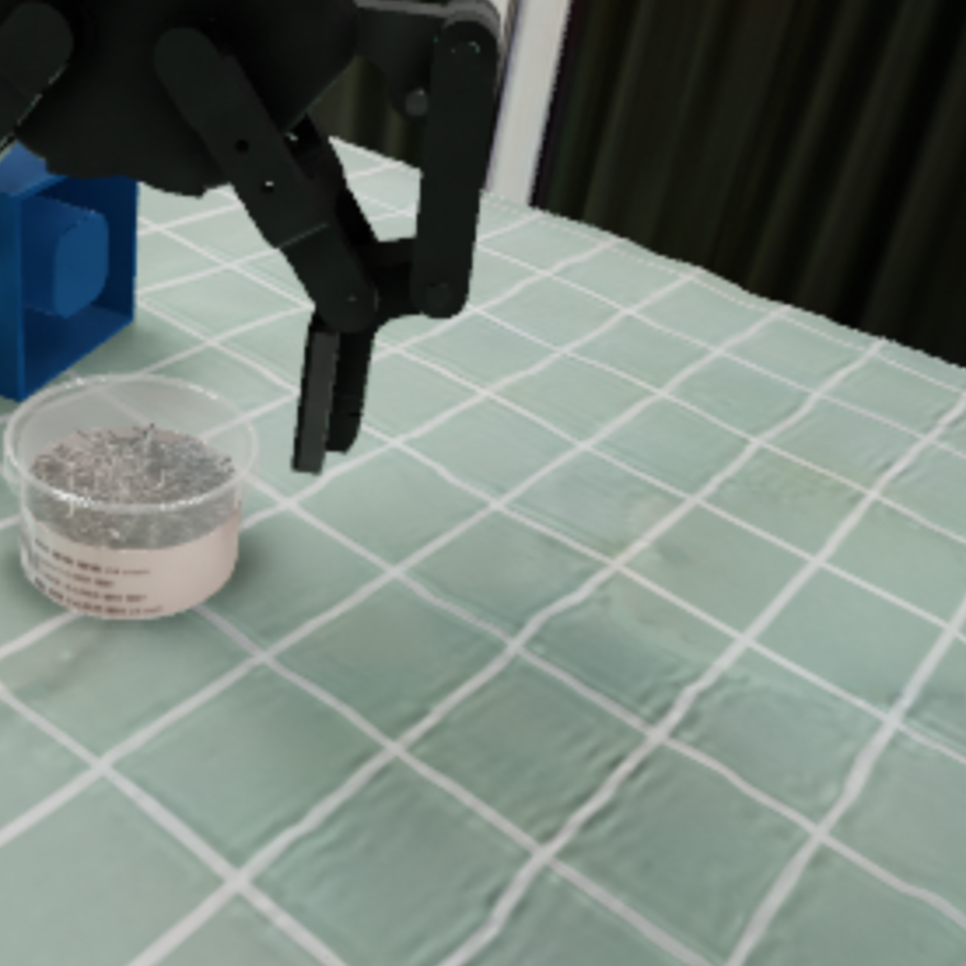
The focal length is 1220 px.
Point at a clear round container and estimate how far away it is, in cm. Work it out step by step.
Position in the image: (124, 572)
Opposite edges: (21, 558), (234, 565)
Span in the image = √((234 − 21)² + (565 − 558)²) = 213 px
Real span ≈ 4.9 cm
Depth = focal length × real span / span in the image = 1220 × 4.9 / 213 = 28.1 cm
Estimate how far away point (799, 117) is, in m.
0.727
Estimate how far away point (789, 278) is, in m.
0.762
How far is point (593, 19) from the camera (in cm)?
80.6
